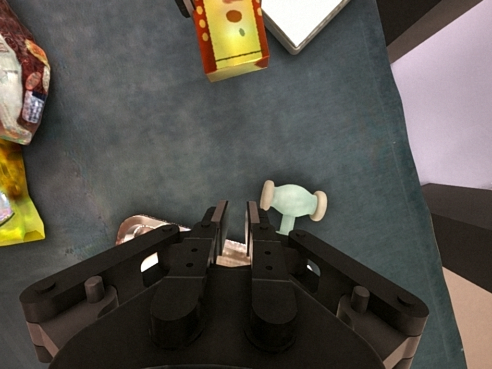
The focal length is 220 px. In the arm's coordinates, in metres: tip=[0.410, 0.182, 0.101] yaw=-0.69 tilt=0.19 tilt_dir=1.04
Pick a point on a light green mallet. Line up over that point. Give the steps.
Light green mallet: pixel (297, 204)
Going straight down, the gripper lands at: (242, 193)
Offset right in the picture ≈ 0.059 m
Offset up in the picture ≈ -0.003 m
Picture right, in the arm's axes = (cos(yaw), sin(yaw)) = (cos(-0.69), sin(-0.69)) = (0.771, -0.637)
Picture up, in the arm's axes = (-sin(yaw), cos(yaw)) = (0.637, 0.771)
Move = offset right × picture right + offset up × picture up = 0.059 × (0.771, -0.637) + (-0.003) × (0.637, 0.771) = (0.044, -0.040) m
New position = tip + move = (0.410, 0.182) + (0.044, -0.040) = (0.454, 0.142) m
Distance to move = √(0.044² + (-0.040)²) = 0.059 m
Lined up before the move (within 0.02 m)? 0.059 ≥ 0.02, so no
